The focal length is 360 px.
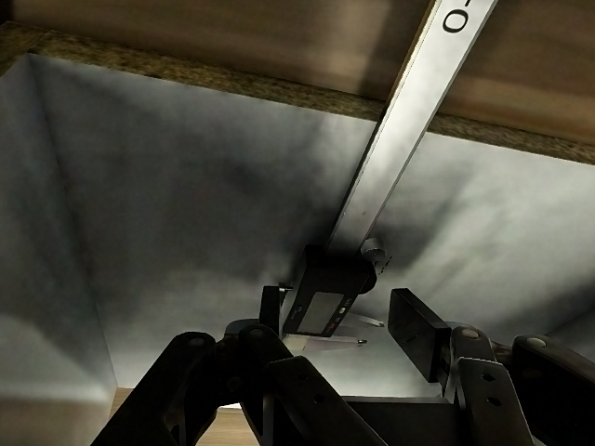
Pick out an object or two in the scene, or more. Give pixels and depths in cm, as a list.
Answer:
- digital caliper (325,281): 16.8 cm

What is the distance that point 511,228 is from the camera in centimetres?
16.9

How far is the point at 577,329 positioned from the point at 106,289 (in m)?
0.28

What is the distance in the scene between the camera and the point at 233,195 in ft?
0.47

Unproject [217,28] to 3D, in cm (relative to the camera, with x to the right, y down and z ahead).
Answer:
(-2.6, -6.1, 11.3)

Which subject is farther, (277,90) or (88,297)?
(88,297)

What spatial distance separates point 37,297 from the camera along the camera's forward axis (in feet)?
0.41

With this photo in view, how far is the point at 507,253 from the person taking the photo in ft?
0.60

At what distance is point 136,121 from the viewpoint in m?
0.12

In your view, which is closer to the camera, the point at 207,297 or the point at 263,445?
the point at 263,445

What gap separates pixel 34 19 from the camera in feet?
0.35

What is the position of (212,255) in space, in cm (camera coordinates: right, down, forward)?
(-4.1, 1.5, 17.2)

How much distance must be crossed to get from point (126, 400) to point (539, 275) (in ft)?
0.67

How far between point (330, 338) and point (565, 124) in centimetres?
15.9

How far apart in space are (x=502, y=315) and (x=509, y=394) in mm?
163

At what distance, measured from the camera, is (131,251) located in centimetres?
16.7

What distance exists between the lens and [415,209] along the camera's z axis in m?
0.16

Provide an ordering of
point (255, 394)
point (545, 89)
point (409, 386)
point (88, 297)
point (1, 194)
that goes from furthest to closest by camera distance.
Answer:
1. point (409, 386)
2. point (88, 297)
3. point (545, 89)
4. point (255, 394)
5. point (1, 194)
